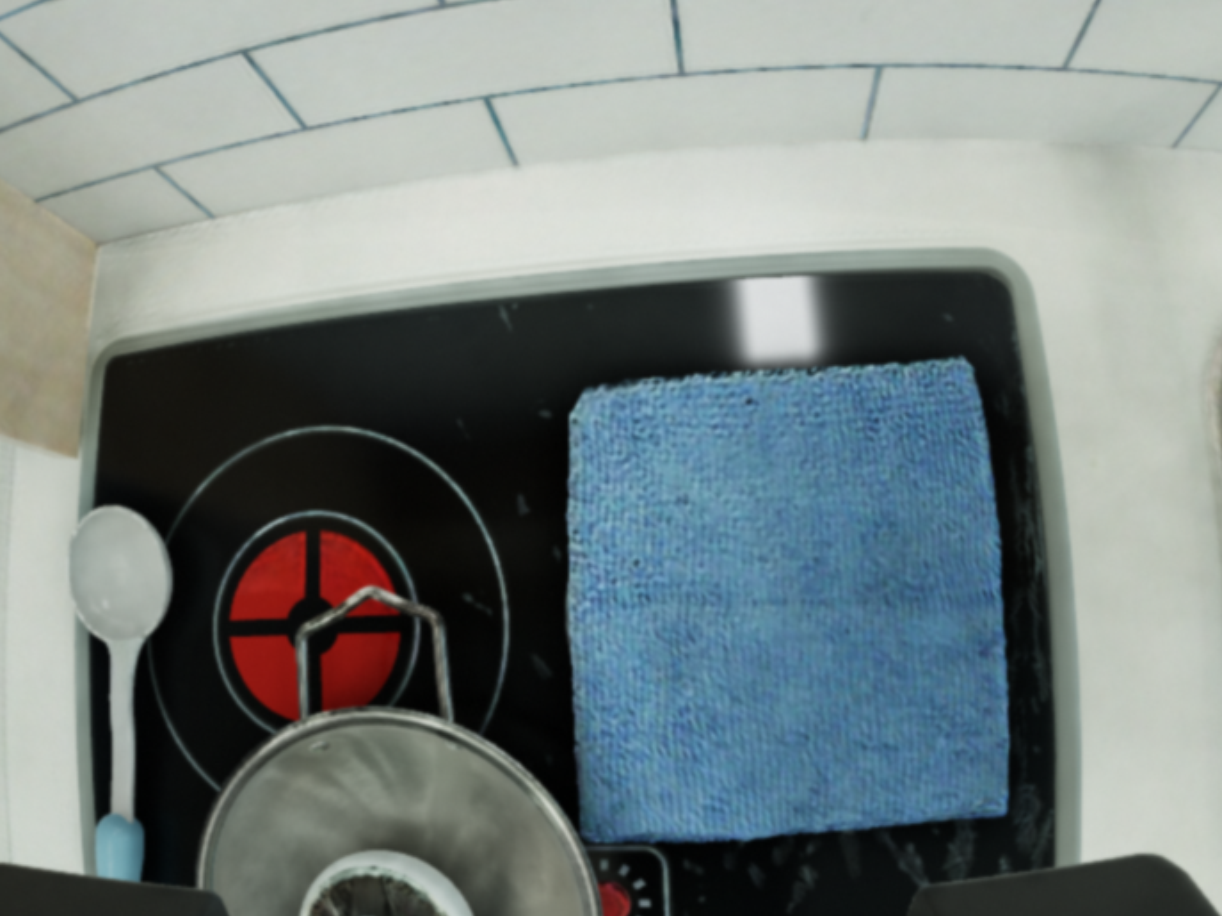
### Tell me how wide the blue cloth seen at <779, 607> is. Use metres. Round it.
roughly 0.10 metres

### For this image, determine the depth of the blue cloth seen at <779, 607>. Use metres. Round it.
roughly 0.20 metres

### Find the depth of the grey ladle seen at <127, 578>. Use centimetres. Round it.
roughly 24 centimetres

